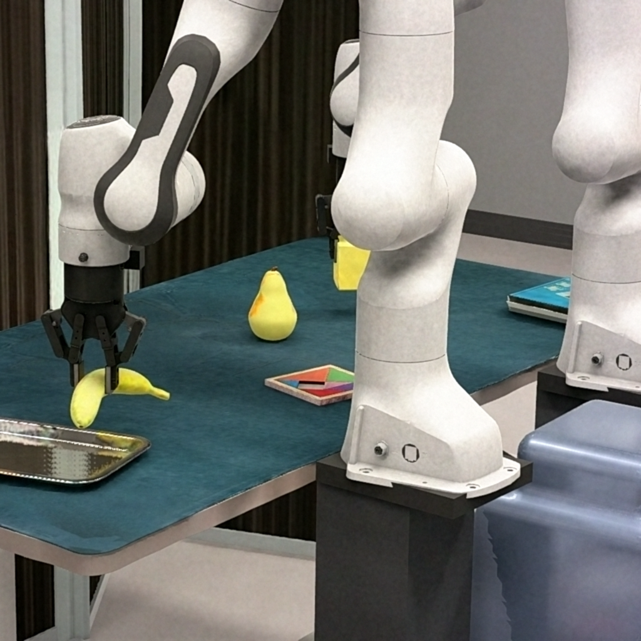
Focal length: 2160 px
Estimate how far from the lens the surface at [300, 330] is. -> 10.7 feet
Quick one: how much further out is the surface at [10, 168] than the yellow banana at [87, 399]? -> 3.1 feet
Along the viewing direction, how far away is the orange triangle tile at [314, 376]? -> 9.9 feet
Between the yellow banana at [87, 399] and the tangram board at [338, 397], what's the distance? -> 1.3 feet
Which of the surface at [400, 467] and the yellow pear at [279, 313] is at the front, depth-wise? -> The surface at [400, 467]
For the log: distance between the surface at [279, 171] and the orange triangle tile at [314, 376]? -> 3.9 feet
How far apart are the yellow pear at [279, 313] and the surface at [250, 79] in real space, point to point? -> 3.4 feet
